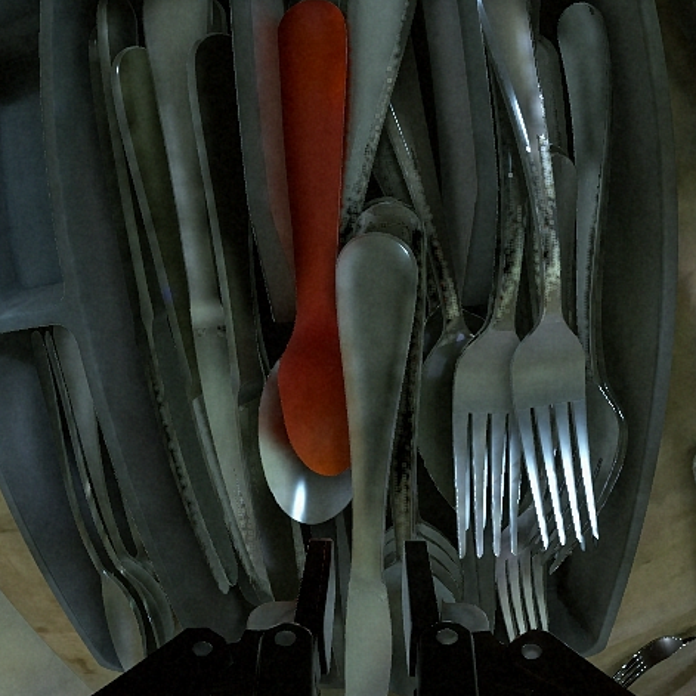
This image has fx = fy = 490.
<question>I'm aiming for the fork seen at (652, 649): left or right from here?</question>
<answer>Right</answer>
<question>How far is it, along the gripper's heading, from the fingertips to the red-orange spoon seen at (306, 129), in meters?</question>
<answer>Roughly 0.030 meters</answer>
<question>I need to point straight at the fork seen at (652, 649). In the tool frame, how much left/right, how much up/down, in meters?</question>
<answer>Right 0.189 meters, down 0.159 meters</answer>
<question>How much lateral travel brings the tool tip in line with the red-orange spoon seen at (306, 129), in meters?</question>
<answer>Left 0.019 meters</answer>
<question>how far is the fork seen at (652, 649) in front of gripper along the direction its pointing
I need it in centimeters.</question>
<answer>Roughly 7.3 centimeters</answer>
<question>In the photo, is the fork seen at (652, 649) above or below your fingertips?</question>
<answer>Below</answer>
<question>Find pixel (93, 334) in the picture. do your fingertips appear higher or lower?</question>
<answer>Lower</answer>
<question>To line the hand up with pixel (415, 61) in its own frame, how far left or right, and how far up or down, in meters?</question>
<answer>Right 0.016 meters, up 0.158 meters</answer>
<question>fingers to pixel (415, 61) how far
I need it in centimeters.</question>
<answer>Roughly 16.7 centimeters</answer>
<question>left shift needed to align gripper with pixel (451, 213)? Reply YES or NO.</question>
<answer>NO</answer>
